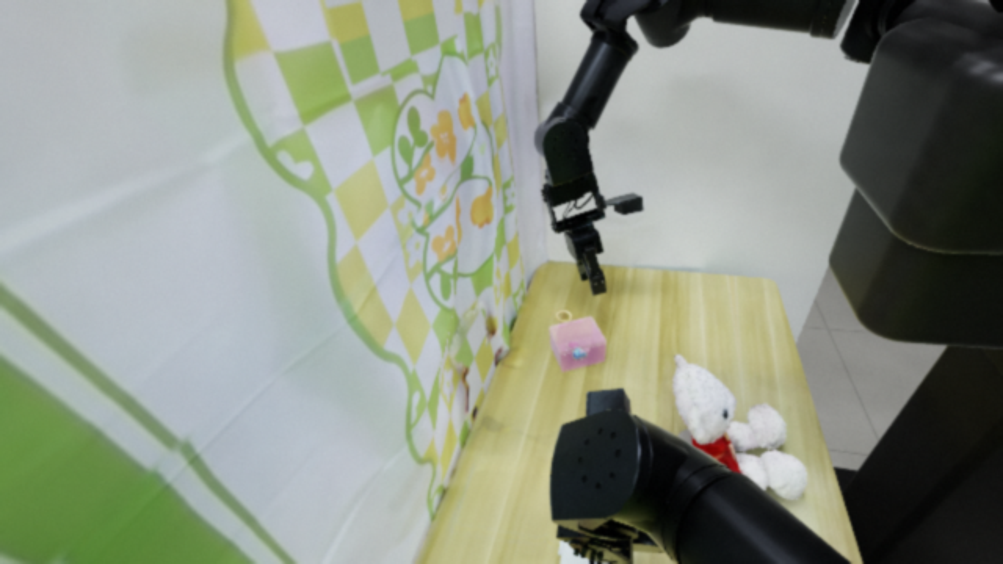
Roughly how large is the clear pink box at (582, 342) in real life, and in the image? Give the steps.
Real span: about 11.8 cm
Opposite edges: (551, 350), (604, 337)
Apparent span = sqrt((604 - 551)^2 + (350 - 337)^2) = 55 px
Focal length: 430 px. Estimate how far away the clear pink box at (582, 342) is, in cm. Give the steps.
Depth = focal length * real span / apparent span = 430 * 11.8 / 55 = 92.3 cm
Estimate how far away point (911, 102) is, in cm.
39.5
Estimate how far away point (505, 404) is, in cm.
84.0
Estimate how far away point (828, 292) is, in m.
2.009
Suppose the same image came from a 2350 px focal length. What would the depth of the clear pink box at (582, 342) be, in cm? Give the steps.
Depth = focal length * real span / apparent span = 2350 * 11.8 / 55 = 504.2 cm
